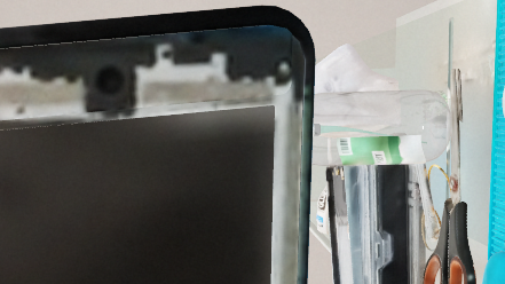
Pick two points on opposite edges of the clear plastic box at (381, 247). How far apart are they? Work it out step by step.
Real size ~ 4.1 cm
Edge pixels: (360, 249), (407, 246)
Size in pixels = sqrt((407 - 360)**2 + (249 - 246)**2) = 47 px
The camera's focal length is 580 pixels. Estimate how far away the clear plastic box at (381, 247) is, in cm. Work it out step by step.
Distance = focal length * real size / size in pixels = 580 * 4.1 / 47 = 50.6 cm
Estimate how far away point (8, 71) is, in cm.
9.6
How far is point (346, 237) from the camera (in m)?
0.56
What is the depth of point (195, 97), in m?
0.10
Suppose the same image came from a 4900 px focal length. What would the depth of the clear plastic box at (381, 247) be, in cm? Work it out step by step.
Distance = focal length * real size / size in pixels = 4900 * 4.1 / 47 = 427.4 cm
